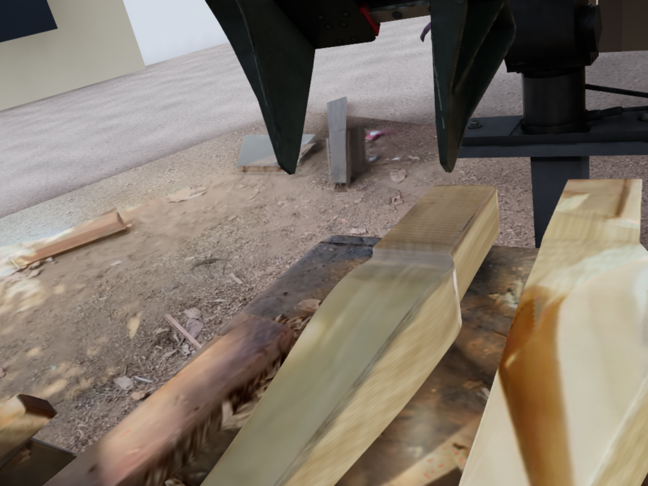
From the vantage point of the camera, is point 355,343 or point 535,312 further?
point 355,343

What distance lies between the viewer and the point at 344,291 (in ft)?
1.020

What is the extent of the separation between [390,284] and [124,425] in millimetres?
174

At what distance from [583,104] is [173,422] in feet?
1.665

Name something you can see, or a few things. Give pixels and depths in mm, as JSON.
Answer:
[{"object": "light wood curved leg", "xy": [395, 351], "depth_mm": 281}]

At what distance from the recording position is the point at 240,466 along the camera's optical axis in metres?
0.261

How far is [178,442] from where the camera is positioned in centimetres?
31.2

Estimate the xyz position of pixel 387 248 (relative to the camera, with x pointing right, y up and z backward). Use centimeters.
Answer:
(4.4, -0.4, -39.3)

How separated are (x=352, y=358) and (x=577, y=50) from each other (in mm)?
420

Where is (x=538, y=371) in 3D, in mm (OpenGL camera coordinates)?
(88, -52, -233)

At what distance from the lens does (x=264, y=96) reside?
29.2 centimetres

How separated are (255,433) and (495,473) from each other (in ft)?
0.374

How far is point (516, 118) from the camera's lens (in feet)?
2.174

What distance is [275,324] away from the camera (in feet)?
1.277

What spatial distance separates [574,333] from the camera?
24.1 centimetres

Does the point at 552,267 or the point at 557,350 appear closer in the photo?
the point at 557,350

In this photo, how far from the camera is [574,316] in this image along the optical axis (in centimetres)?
24.9

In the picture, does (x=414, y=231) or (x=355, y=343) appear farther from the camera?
(x=414, y=231)
